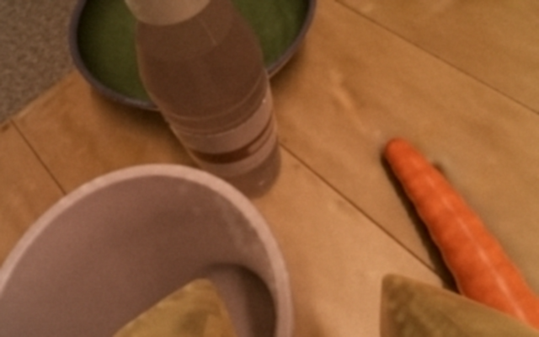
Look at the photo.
Under 8 cm from my fingertips to the orange carrot at pixel column 492, row 286? Return a boolean.
=> False
Compute the distance between the fingertips and point column 82, row 154. Answer in centimetres. No need to be exact. Answer in a sentence.
=> Measured from the fingertips, point column 82, row 154 is 25 cm away.
How far to go forward till I'm level with point column 370, row 9? Answer in centimetres. No need to be exact. Answer in a sentence.
=> Counting only the direction the gripper points, point column 370, row 9 is ahead of the jaw tips by 21 cm.
